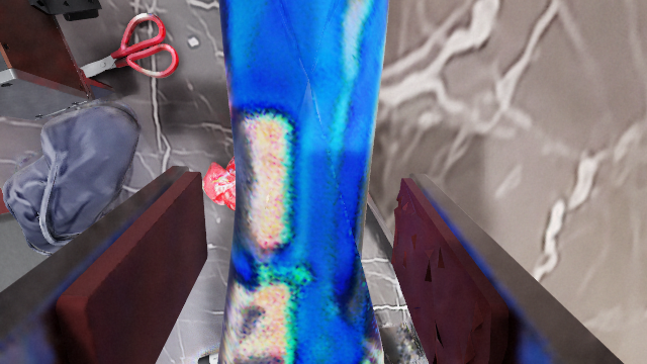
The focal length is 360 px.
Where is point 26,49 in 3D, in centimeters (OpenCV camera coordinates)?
(-17.8, -8.0, 21.9)

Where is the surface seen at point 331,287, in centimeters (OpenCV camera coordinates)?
(0.2, 2.2, 7.6)

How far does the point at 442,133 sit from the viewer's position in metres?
0.13

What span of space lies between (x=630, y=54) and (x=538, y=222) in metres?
0.07

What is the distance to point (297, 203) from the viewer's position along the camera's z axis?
0.238 feet

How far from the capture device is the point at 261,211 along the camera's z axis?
73 millimetres

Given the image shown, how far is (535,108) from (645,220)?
0.202 feet

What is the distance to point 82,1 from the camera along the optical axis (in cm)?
27.1

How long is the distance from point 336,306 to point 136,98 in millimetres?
427

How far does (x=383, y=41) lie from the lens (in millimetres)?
80

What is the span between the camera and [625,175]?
135mm

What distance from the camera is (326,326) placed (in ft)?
0.25

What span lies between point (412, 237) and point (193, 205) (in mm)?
43

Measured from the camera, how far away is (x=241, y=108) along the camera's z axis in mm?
76

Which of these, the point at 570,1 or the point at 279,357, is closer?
the point at 279,357

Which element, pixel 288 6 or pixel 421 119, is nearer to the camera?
pixel 288 6

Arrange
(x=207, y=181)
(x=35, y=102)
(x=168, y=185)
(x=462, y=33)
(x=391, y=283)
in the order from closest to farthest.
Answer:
(x=168, y=185) < (x=462, y=33) < (x=35, y=102) < (x=207, y=181) < (x=391, y=283)
